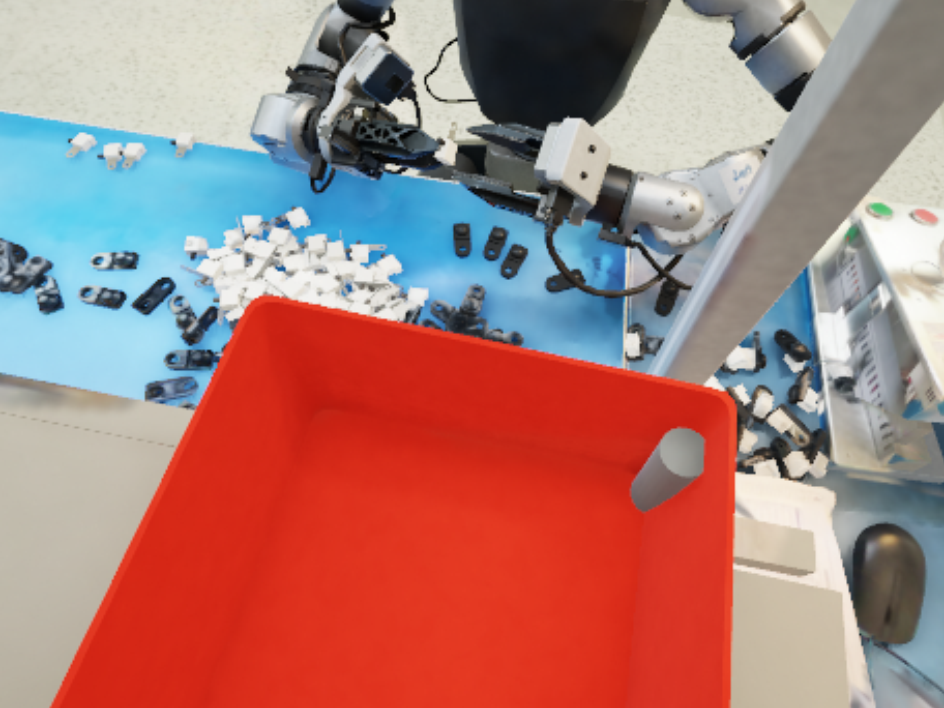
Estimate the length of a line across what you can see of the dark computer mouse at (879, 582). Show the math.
True size: about 6.0 cm
Edge pixels: (853, 582), (924, 582)
Size in pixels = 924 - 853 = 71 px
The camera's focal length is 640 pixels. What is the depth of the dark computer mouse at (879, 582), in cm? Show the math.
Distance = focal length * true size / size in pixels = 640 * 6.0 / 71 = 54.1 cm
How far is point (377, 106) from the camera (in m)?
0.550
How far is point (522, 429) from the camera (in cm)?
34.5
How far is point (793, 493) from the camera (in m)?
0.573
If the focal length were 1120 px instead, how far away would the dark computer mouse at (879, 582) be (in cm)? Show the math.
Distance = focal length * true size / size in pixels = 1120 * 6.0 / 71 = 94.6 cm
